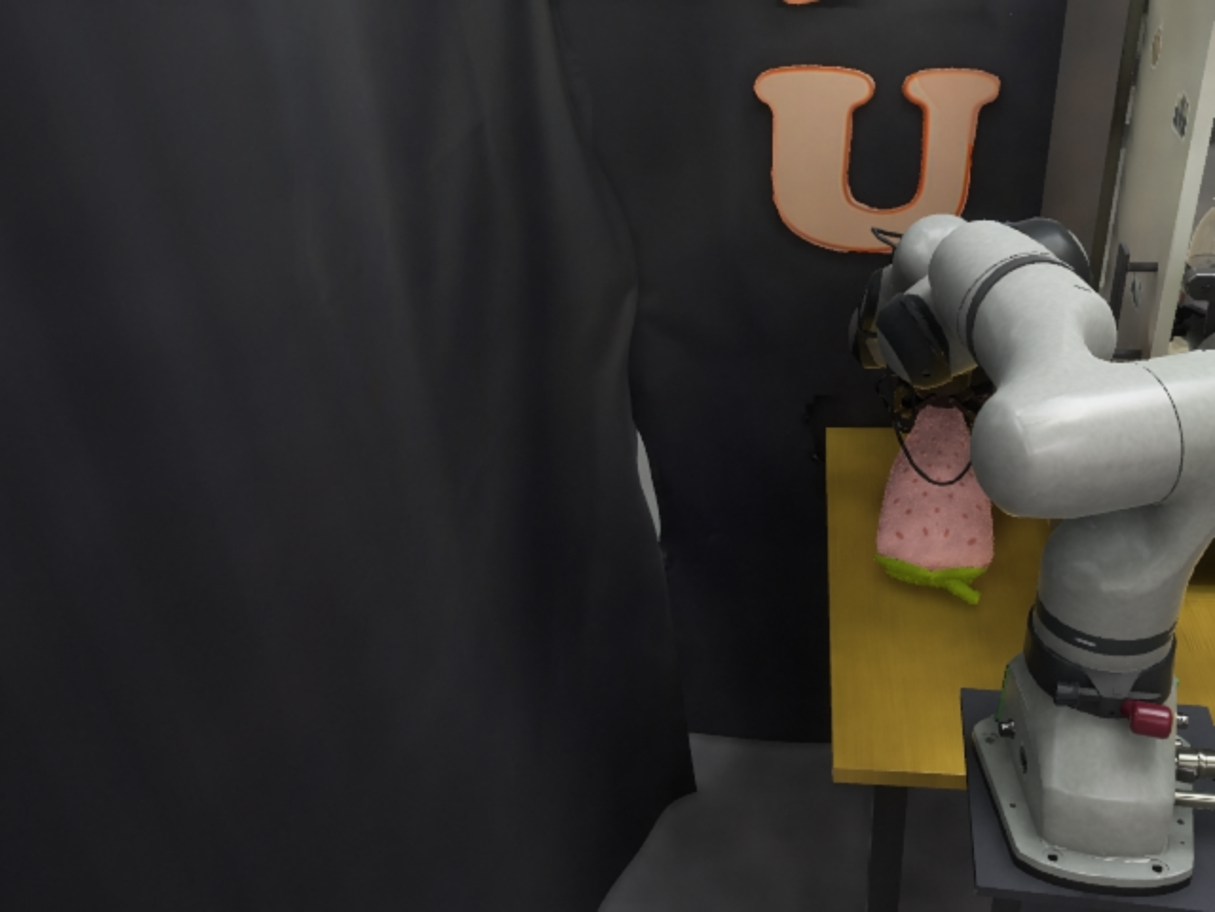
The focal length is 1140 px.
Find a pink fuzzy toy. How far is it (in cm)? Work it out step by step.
Location: (933, 529)
Opposite edges: (881, 513), (992, 540)
Span in the image = √((992 − 881)² + (540 − 513)²) = 114 px
Actual span ≈ 15.5 cm
Depth = focal length × actual span ÷ span in the image = 1140 × 15.5 ÷ 114 = 155.0 cm
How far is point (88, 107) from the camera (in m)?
0.671
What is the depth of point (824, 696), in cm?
227.6
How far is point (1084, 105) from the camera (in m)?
1.339
